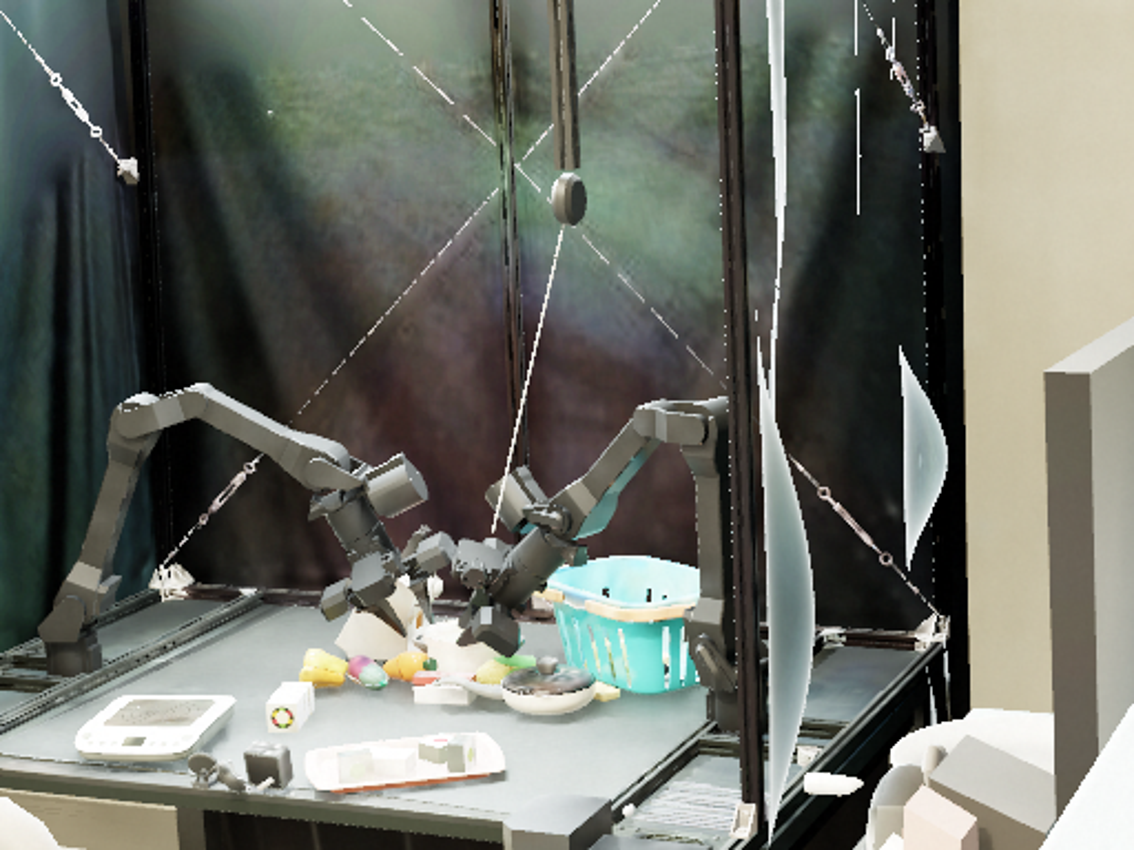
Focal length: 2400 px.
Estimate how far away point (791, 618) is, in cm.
231.5
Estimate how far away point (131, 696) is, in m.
2.991
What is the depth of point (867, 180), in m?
3.093
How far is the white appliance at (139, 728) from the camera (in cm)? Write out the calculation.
True span ≈ 16.7 cm
Edge pixels: (82, 728), (223, 728)
Apparent span = 223 − 82 = 141 px
Depth = focal length × true span ÷ apparent span = 2400 × 16.7 ÷ 141 = 284.3 cm
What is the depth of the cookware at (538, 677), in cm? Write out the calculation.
True span ≈ 11.5 cm
Edge pixels: (503, 677), (595, 677)
Apparent span = 595 − 503 = 92 px
Depth = focal length × true span ÷ apparent span = 2400 × 11.5 ÷ 92 = 300.0 cm
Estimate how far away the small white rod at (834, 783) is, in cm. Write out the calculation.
True span ≈ 4.7 cm
Edge pixels: (804, 783), (861, 783)
Apparent span = 861 − 804 = 57 px
Depth = focal length × true span ÷ apparent span = 2400 × 4.7 ÷ 57 = 197.9 cm
